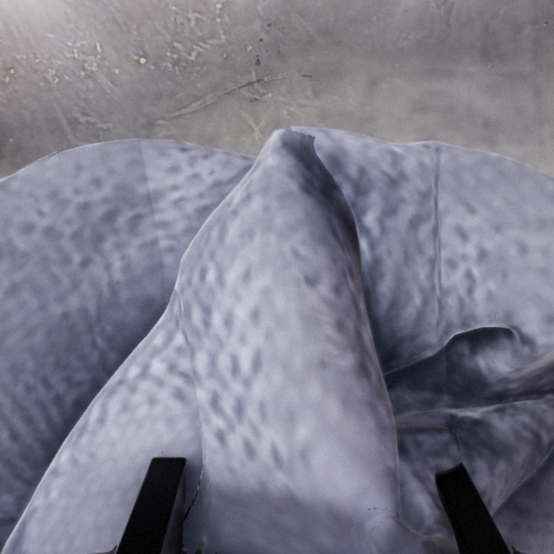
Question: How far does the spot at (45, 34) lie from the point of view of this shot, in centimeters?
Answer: By my estimate, the spot at (45, 34) is 31.1 cm from the camera.

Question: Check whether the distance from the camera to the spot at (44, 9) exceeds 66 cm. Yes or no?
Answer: no

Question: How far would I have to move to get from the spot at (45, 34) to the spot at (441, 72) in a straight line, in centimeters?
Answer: The real-world distance between the spot at (45, 34) and the spot at (441, 72) is approximately 20.7 cm.

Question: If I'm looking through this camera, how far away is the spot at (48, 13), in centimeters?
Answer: Looking through the camera, the spot at (48, 13) is about 30.6 cm away.

